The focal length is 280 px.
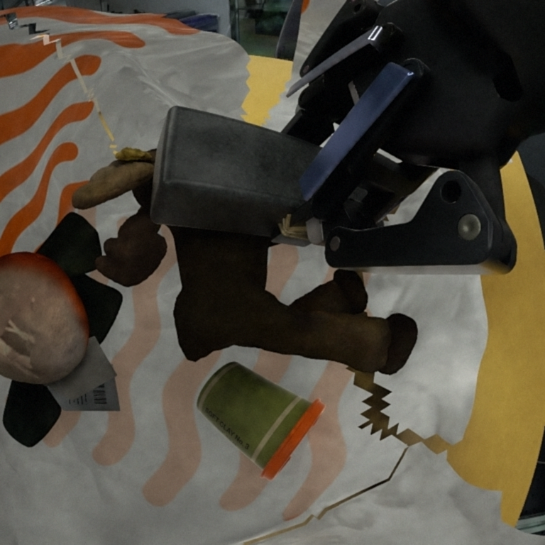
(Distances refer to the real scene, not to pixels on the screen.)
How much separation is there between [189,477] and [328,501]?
0.267ft

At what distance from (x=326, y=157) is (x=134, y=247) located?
0.154 meters

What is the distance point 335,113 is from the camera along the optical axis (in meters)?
0.123

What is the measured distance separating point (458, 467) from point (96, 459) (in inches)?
9.68

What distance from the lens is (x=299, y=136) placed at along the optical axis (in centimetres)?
13.9

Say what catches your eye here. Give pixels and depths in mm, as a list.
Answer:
- dark grey eraser (250, 177): 112 mm
- round plush toy (67, 310): 118 mm
- brown plush moose (228, 297): 131 mm

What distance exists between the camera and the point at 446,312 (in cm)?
13.8

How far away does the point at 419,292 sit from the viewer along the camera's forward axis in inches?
6.20

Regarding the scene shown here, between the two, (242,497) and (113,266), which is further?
(113,266)

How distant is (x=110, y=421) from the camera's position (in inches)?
5.63

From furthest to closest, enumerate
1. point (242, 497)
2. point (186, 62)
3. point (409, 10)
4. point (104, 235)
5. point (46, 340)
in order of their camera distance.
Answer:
point (104, 235) → point (186, 62) → point (242, 497) → point (46, 340) → point (409, 10)

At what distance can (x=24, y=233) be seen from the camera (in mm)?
153

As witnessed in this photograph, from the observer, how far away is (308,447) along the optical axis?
13.5 cm

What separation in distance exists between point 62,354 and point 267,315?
0.357 ft

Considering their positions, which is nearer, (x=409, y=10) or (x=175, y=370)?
(x=409, y=10)

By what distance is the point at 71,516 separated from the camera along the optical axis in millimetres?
99

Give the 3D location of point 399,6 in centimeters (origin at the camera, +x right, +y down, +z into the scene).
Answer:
(4.8, -10.1, 6.4)

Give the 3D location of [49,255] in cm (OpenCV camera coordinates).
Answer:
(-17.6, -1.3, 17.2)
